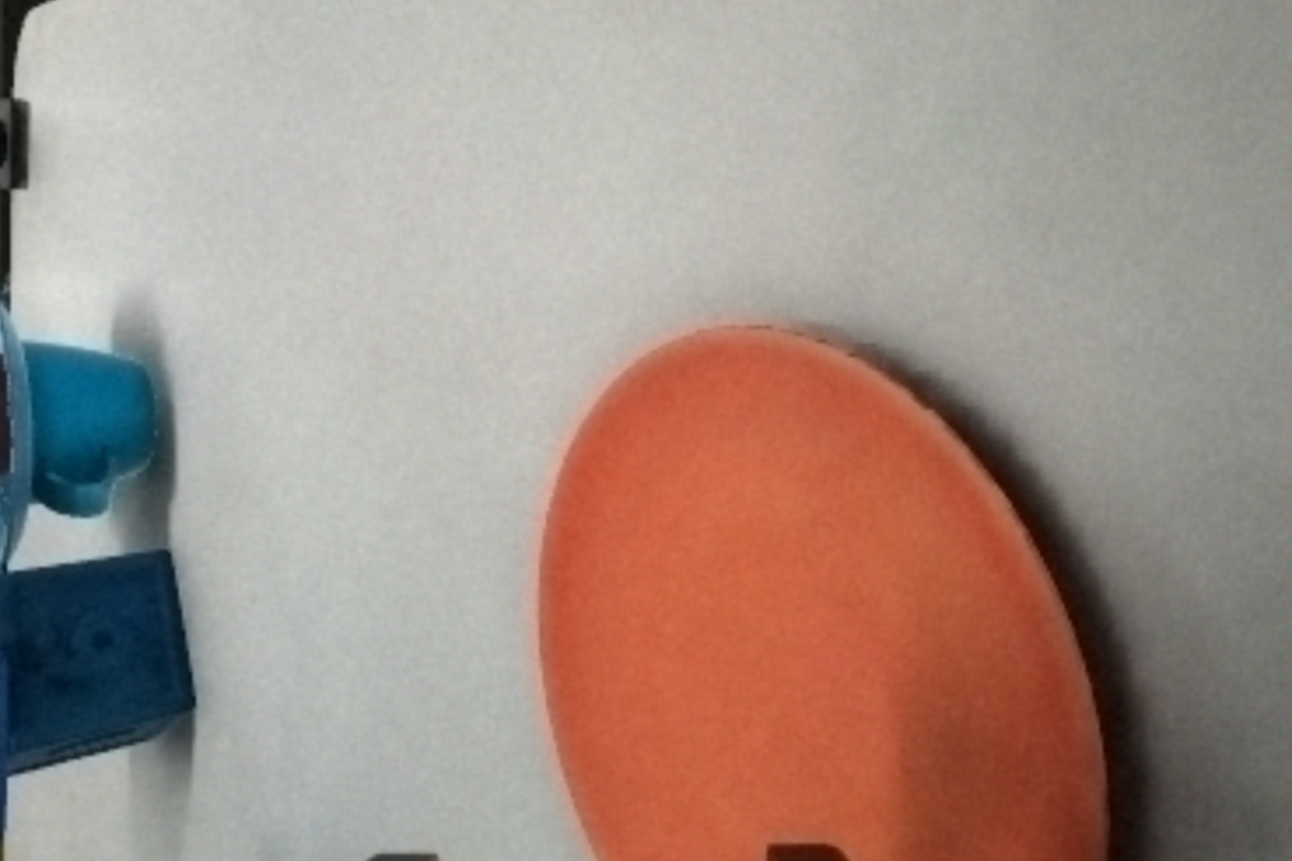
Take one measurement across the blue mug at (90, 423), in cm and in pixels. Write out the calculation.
True span: about 6.0 cm
Endpoints: (87, 350), (95, 517)
Span in the image = sqrt((95 - 87)^2 + (517 - 350)^2) = 167 px
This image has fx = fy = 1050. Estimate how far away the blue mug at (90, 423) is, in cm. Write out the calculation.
Distance = focal length * true span / span in the image = 1050 * 6.0 / 167 = 37.7 cm
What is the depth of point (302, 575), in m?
0.278
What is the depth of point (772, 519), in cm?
14.6
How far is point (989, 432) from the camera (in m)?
0.124
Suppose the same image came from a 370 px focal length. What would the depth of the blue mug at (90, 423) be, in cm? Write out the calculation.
Distance = focal length * true span / span in the image = 370 * 6.0 / 167 = 13.3 cm
